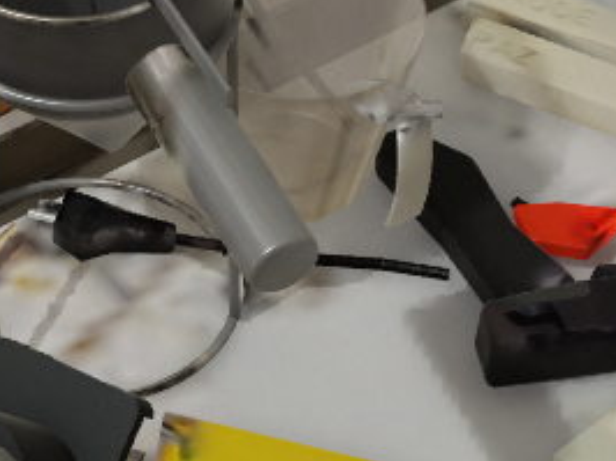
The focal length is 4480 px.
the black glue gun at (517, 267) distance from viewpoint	1.9m
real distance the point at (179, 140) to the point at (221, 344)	0.2m
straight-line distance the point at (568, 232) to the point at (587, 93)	0.1m
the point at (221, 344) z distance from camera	1.9m
